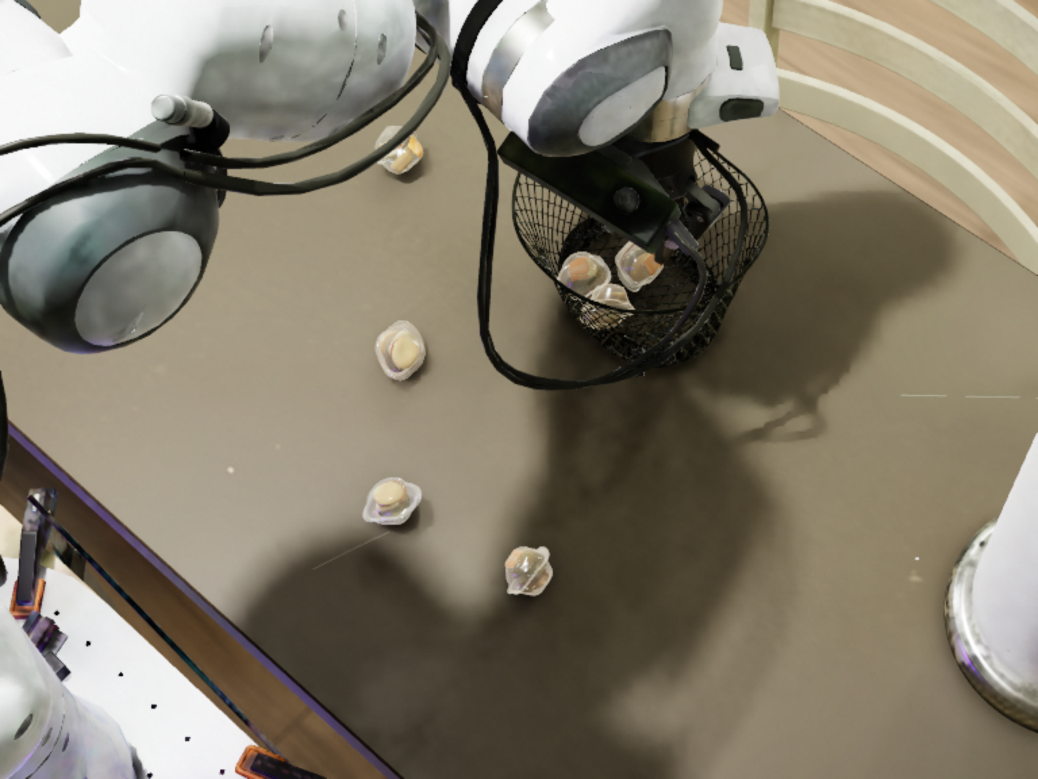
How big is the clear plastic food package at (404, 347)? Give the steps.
Physical size ≈ 3.9 cm
Edge pixels: (381, 366), (420, 335)
Apparent size = √((420 − 381)² + (366 − 335)²) = 50 px
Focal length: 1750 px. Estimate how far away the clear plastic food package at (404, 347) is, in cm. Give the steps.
Depth = focal length × physical size ÷ apparent size = 1750 × 3.9 ÷ 50 = 136.5 cm
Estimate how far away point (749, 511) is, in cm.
132.8
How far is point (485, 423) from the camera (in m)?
1.374
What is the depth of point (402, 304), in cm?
143.2
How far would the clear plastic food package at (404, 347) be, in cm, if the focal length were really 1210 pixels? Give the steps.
Depth = focal length × physical size ÷ apparent size = 1210 × 3.9 ÷ 50 = 94.4 cm
